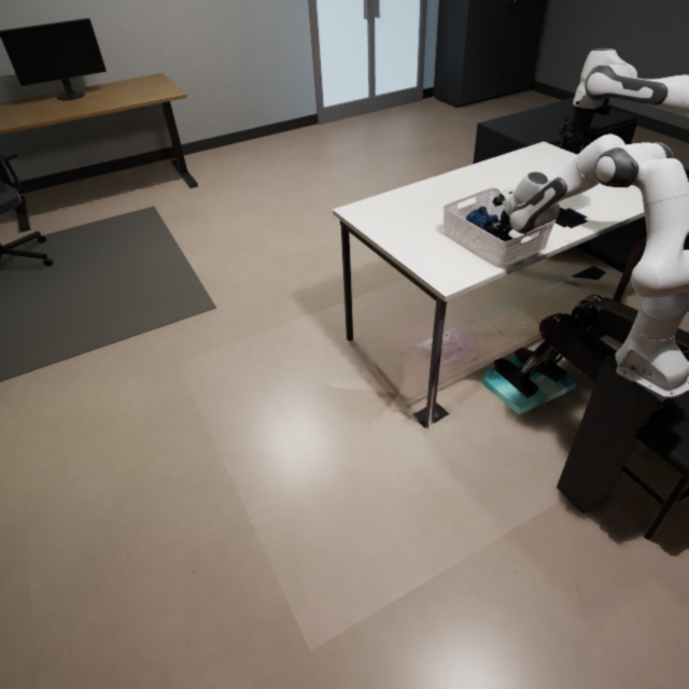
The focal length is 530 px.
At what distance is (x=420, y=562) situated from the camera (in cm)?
194.0

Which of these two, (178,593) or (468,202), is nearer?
(178,593)

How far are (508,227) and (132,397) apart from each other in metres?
1.919

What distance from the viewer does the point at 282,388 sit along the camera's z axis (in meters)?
2.637

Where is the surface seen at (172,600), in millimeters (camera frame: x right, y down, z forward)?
(-606, 903, 1880)

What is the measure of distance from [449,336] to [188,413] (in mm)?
1399

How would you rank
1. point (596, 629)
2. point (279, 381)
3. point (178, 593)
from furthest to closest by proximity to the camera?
1. point (279, 381)
2. point (178, 593)
3. point (596, 629)

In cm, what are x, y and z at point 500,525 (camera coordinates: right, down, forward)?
(59.4, 69.2, 203.2)

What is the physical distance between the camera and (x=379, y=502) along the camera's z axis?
2.133 metres

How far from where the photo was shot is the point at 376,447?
2338 mm

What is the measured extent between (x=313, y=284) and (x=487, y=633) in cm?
213.3

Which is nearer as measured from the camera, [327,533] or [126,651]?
[126,651]

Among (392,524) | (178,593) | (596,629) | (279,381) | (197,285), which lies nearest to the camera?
(596,629)

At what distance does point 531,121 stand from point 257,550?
2.909 m

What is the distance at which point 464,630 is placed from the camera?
1760 millimetres

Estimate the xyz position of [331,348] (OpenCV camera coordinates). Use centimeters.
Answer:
(-7.2, 2.0, 284.2)

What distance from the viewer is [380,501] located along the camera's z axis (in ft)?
7.010

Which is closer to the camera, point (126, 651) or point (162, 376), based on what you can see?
point (126, 651)

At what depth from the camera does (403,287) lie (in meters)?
3.222

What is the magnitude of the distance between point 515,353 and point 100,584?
6.741ft

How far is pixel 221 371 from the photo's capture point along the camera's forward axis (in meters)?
2.744

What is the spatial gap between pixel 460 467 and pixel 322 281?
1541 millimetres

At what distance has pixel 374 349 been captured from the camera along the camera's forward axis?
2819 millimetres
